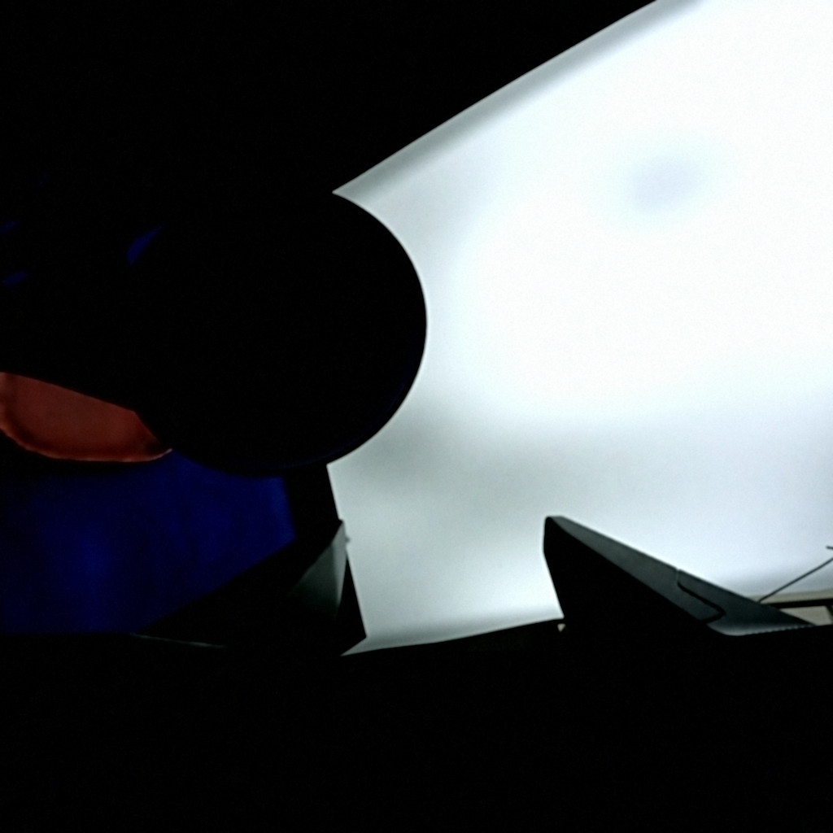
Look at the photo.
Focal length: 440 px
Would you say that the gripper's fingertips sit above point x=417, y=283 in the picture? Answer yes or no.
No.
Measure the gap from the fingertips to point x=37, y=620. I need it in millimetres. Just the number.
336
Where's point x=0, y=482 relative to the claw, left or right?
left
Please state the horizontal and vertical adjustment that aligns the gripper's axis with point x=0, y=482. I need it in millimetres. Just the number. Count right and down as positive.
[-288, 62]
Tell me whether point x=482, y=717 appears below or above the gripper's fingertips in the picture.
Below.
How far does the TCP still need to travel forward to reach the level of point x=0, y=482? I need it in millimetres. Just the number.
186
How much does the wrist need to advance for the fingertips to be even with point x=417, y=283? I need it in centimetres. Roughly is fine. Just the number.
13
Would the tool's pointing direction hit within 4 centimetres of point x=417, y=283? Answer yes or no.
No.
